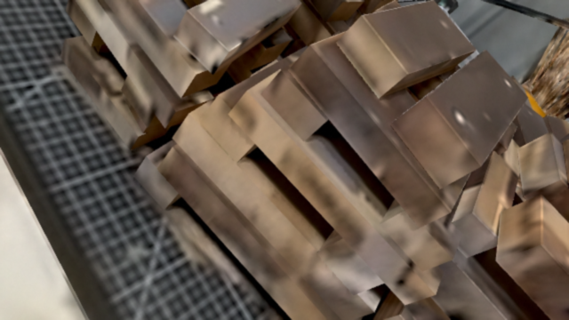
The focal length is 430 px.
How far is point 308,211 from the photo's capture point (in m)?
0.161

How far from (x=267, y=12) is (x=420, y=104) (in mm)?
88

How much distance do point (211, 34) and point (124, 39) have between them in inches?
1.54

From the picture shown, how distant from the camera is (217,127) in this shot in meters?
0.150

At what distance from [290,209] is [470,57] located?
0.316 meters

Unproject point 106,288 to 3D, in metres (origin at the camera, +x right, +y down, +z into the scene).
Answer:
(-0.067, 0.048, 0.161)

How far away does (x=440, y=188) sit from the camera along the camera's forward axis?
11.8 cm

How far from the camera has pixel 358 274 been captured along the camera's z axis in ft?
0.482

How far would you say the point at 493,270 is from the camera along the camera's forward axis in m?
0.146

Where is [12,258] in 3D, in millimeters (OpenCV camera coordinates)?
(-52, 19, 83)

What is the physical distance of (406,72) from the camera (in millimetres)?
116

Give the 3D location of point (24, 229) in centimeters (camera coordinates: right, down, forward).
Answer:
(-5.2, 1.4, 8.7)

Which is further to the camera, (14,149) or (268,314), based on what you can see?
(268,314)

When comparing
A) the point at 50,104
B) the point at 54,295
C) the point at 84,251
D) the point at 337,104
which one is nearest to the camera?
the point at 54,295

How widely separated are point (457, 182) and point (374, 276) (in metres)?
0.042

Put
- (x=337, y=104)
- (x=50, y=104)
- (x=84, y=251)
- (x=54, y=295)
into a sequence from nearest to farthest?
(x=54, y=295), (x=337, y=104), (x=84, y=251), (x=50, y=104)

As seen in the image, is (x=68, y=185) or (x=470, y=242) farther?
(x=68, y=185)

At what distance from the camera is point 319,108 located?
0.127 metres

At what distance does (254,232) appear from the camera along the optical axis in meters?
0.164

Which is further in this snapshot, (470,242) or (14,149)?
(14,149)

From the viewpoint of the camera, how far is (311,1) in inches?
8.82

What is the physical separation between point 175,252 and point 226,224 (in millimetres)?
31
